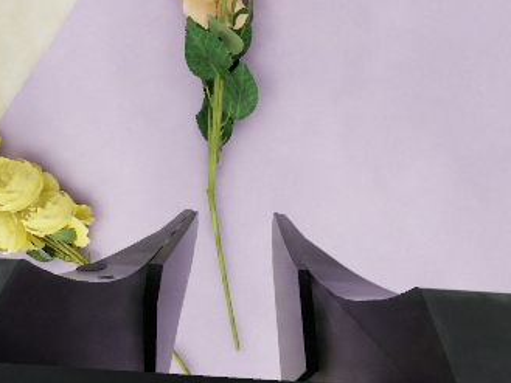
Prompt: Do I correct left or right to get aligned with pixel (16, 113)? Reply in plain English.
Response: From the hand's current position, pixel (16, 113) is to the left.

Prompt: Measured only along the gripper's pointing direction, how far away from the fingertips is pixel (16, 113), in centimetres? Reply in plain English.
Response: Along the gripper's pointing direction, pixel (16, 113) lies ahead of the fingertips by 17.3 cm.

